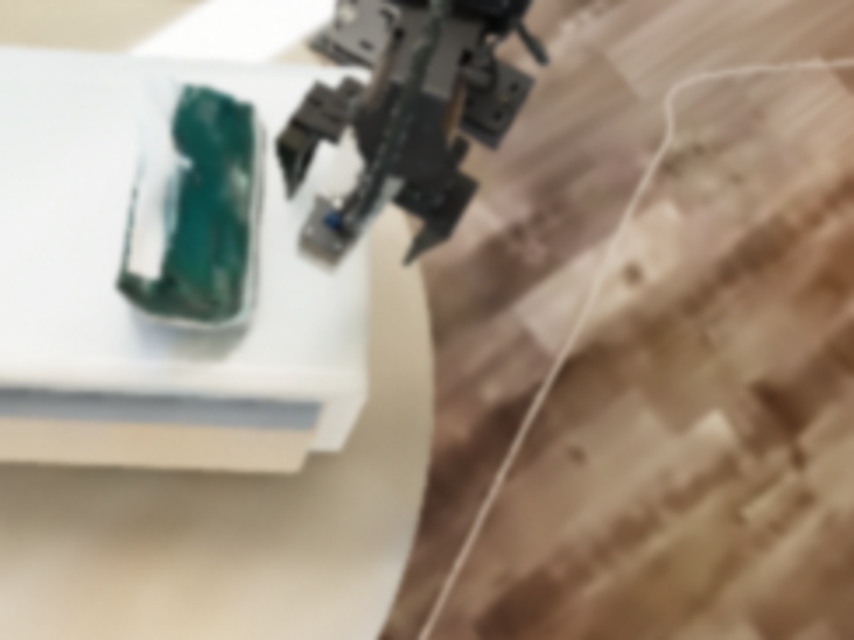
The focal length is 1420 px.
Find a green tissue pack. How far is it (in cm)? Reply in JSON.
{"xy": [204, 169], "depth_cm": 97.4}
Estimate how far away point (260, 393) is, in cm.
99.6
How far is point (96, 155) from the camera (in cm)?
104.3
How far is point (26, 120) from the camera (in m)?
1.048
